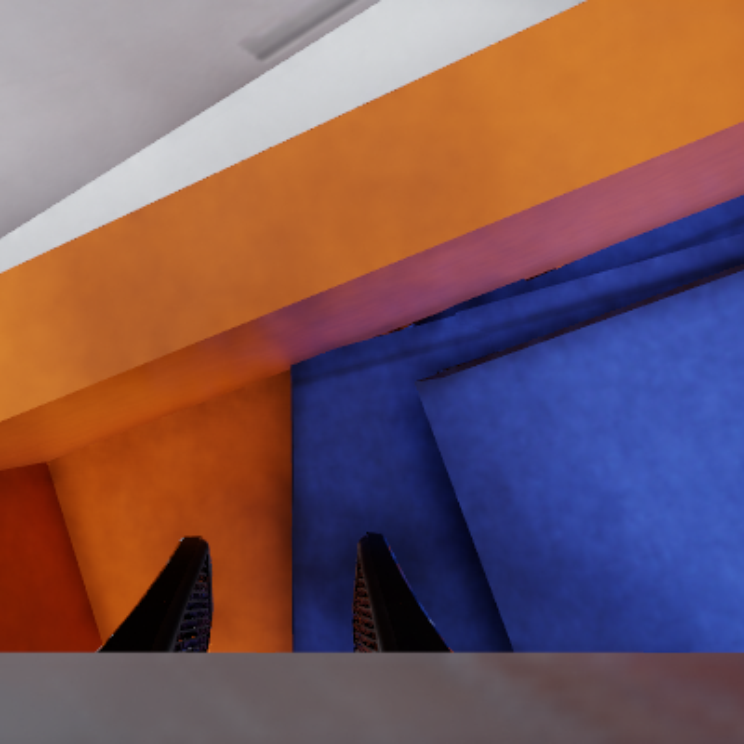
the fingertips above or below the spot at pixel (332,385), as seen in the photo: below
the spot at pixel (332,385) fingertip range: 43 millimetres
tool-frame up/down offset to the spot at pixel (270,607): down by 29 millimetres
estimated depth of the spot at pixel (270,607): 169 millimetres
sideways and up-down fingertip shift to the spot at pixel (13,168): left by 71 millimetres / up by 69 millimetres
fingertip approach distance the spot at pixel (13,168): 72 millimetres
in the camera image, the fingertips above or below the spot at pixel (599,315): below
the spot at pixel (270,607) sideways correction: left by 4 millimetres
